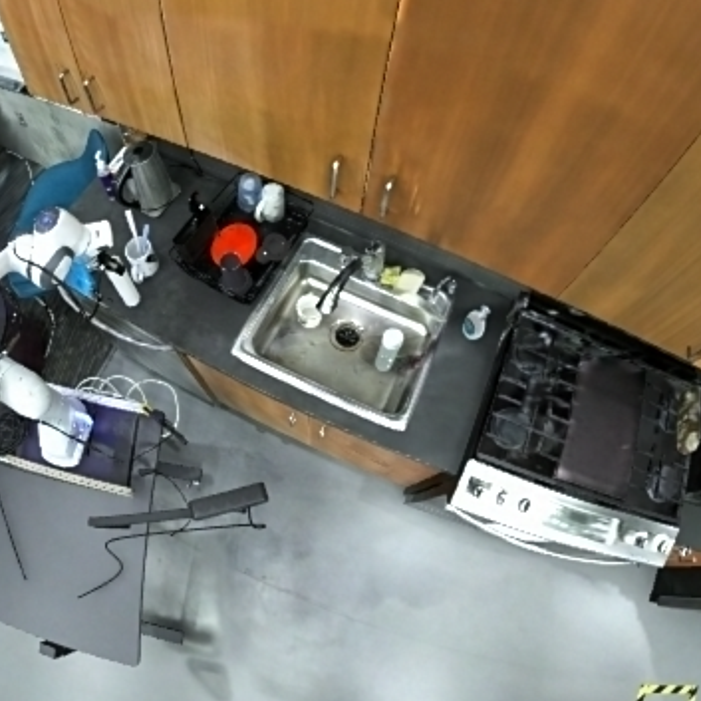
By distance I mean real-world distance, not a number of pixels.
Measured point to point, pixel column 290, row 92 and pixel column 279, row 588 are 191cm apart.
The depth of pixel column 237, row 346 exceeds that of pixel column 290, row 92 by 63cm.
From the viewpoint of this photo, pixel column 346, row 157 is 81cm away.
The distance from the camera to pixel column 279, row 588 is 187cm.
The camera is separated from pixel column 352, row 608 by 186cm.
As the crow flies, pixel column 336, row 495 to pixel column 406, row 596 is 57cm.
